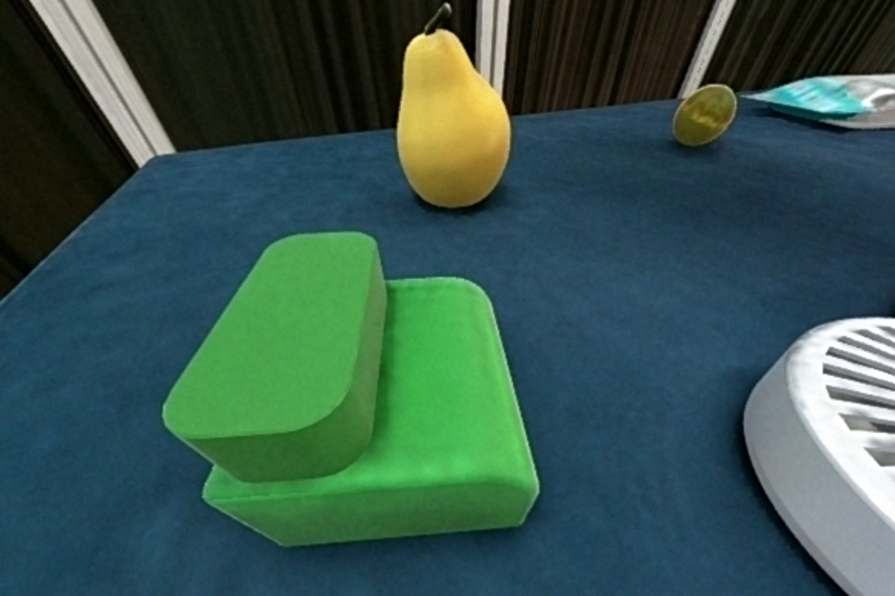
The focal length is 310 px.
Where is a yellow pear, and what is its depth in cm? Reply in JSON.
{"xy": [435, 142], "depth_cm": 17.9}
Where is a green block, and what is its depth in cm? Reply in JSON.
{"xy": [376, 433], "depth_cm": 6.1}
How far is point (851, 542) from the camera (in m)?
0.063
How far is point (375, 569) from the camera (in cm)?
7.5
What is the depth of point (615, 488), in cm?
8.7
